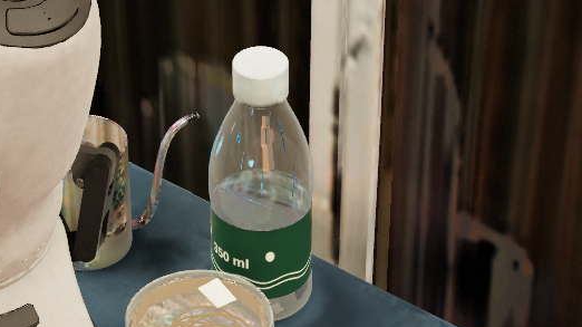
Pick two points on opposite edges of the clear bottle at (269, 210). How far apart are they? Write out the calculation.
Real size ~ 5.9 cm
Edges: (211, 210), (311, 210)
Size in pixels = 311 - 211 = 100 px
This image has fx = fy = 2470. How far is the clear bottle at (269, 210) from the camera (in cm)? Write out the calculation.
Depth = focal length * real size / size in pixels = 2470 * 5.9 / 100 = 145.7 cm
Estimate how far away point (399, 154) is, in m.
1.581
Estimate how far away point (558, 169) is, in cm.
154.3
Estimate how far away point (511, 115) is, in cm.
153.3
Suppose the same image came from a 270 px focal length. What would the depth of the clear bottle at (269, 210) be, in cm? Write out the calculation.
Depth = focal length * real size / size in pixels = 270 * 5.9 / 100 = 15.9 cm
